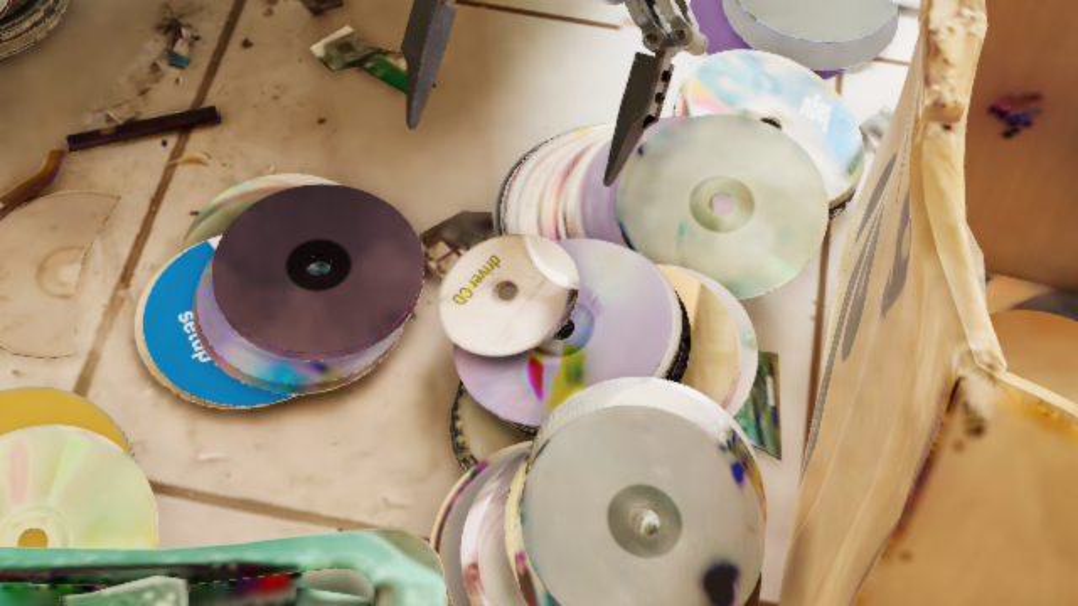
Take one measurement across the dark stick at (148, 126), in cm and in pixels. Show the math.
Actual size ≈ 9.2 cm
Endpoints: (67, 144), (217, 112)
Size in the image = √((217 - 67)² + (144 - 112)²) = 153 px
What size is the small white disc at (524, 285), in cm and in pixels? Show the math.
Actual size ≈ 8.0 cm
Endpoints: (441, 328), (572, 262)
Size in the image = √((572 - 441)² + (328 - 262)²) = 147 px
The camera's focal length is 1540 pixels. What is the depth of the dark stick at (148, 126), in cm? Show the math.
Distance = focal length × actual size / size in the image = 1540 × 9.2 / 153 = 92.6 cm
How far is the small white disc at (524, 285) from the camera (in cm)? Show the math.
Distance = focal length × actual size / size in the image = 1540 × 8.0 / 147 = 83.8 cm
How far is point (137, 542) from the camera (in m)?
0.728
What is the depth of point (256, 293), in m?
0.868
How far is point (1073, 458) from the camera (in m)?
0.451
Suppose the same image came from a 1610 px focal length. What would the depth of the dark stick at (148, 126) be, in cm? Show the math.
Distance = focal length × actual size / size in the image = 1610 × 9.2 / 153 = 96.8 cm
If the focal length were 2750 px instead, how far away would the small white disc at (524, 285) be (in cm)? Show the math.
Distance = focal length × actual size / size in the image = 2750 × 8.0 / 147 = 149.7 cm
